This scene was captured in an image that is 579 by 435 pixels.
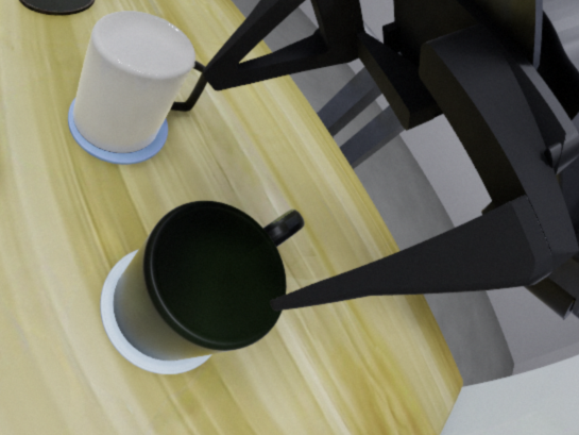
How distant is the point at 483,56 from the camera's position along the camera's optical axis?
74mm

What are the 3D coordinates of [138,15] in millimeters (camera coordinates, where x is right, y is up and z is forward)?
(-118, 163, 208)

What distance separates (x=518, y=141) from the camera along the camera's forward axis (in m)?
0.068

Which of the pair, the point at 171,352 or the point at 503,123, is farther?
the point at 171,352

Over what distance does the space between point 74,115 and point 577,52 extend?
12.67 inches

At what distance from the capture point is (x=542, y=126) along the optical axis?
67mm

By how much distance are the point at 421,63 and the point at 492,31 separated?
0.086 feet

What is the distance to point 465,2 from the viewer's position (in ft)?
0.261

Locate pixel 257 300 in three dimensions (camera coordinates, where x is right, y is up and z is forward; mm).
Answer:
(-16, -43, 165)

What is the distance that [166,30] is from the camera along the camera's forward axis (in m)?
0.220

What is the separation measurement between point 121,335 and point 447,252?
20.6 cm

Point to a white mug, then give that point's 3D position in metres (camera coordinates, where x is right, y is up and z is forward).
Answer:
(120,47), at (-0.114, 0.117, 0.183)

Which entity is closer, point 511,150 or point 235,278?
point 511,150

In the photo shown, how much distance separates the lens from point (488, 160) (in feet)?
0.252

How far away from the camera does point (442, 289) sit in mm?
72

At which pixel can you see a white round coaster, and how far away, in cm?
[106,290], 20.0 cm

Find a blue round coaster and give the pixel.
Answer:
(117, 156)

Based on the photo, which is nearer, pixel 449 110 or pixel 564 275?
pixel 449 110

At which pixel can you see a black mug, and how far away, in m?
(199, 270), 0.152 m

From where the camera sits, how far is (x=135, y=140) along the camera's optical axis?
9.67 inches

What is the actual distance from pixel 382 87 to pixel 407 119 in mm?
24
